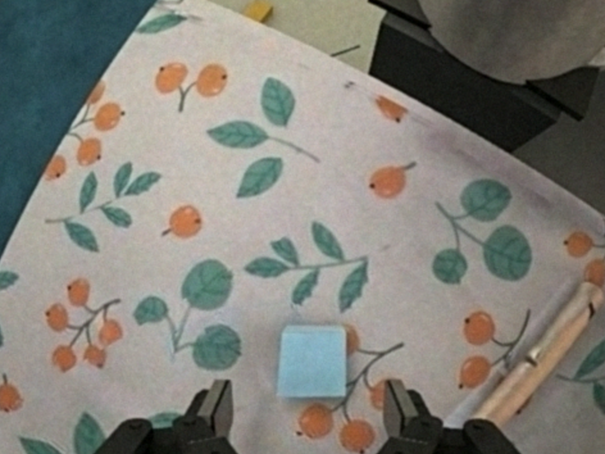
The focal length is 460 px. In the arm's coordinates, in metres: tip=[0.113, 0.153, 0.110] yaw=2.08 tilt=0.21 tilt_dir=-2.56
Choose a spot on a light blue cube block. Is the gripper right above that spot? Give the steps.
Light blue cube block: at (317, 358)
Where the gripper would land: (309, 384)
Offset right in the picture ≈ 0.004 m
Offset up in the picture ≈ 0.014 m
Picture right, in the arm's axes = (cos(yaw), sin(yaw)) = (cos(2.08), sin(2.08)) = (-0.487, 0.873)
Picture up, in the arm's axes = (-sin(yaw), cos(yaw)) = (-0.873, -0.487)
Move = offset right × picture right + offset up × picture up = 0.004 × (-0.487, 0.873) + 0.014 × (-0.873, -0.487) = (-0.014, -0.003) m
Target = tip + move = (0.113, 0.153) + (-0.014, -0.003) = (0.099, 0.150) m
Distance to move = √((-0.014)² + (-0.003)²) = 0.014 m
Lined up (within 0.02 m)? 0.014 < 0.02, so yes
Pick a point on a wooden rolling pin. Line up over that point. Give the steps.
Wooden rolling pin: at (503, 398)
Where the gripper would land: (309, 384)
Offset right in the picture ≈ 0.112 m
Offset up in the picture ≈ -0.018 m
Picture right, in the arm's axes = (cos(yaw), sin(yaw)) = (cos(2.08), sin(2.08)) = (-0.487, 0.873)
Picture up, in the arm's axes = (-sin(yaw), cos(yaw)) = (-0.873, -0.487)
Move = offset right × picture right + offset up × picture up = 0.112 × (-0.487, 0.873) + (-0.018) × (-0.873, -0.487) = (-0.039, 0.107) m
Target = tip + move = (0.113, 0.153) + (-0.039, 0.107) = (0.074, 0.260) m
Distance to move = √((-0.039)² + 0.107²) = 0.114 m
Lined up to begin with (within 0.02 m)? 0.114 ≥ 0.02, so no
